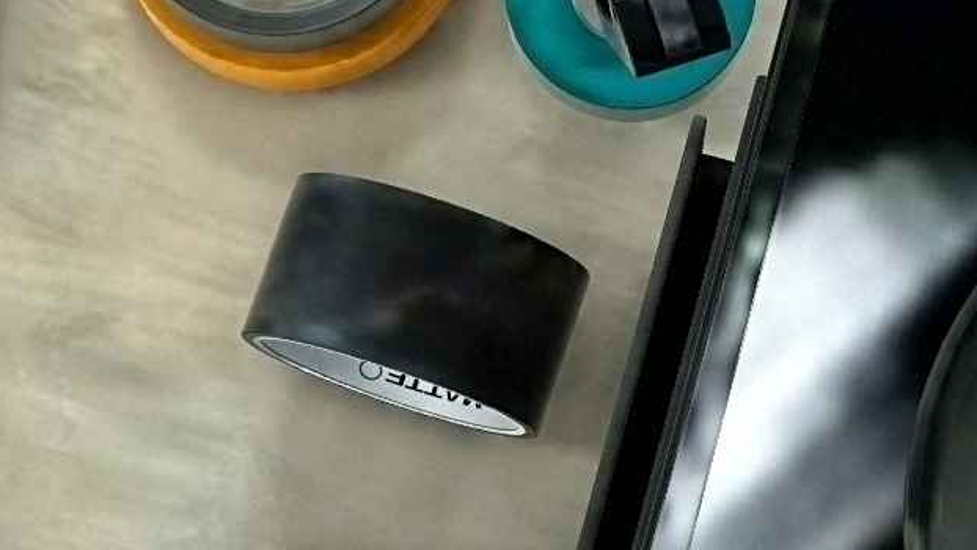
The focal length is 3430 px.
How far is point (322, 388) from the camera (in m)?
1.01
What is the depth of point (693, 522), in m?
0.59
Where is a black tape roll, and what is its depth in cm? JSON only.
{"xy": [483, 329], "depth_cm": 93.1}
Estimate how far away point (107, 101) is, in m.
1.03
